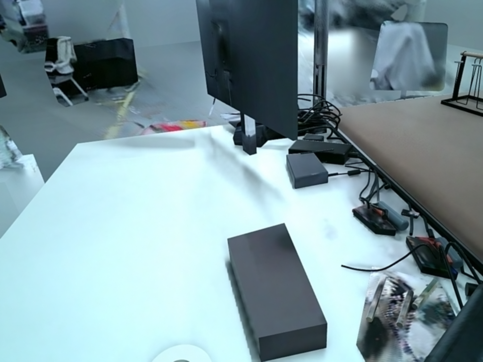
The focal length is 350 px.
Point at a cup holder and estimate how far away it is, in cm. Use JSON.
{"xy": [456, 91], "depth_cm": 134.1}
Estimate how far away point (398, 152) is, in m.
1.011
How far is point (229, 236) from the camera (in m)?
0.755
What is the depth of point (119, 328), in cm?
56.8
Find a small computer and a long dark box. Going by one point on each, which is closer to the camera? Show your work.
Small computer: at (300, 167), depth ≈ 93.5 cm
Long dark box: at (280, 308), depth ≈ 51.1 cm
Compare the depths: 51.1 < 93.5
Closer: long dark box
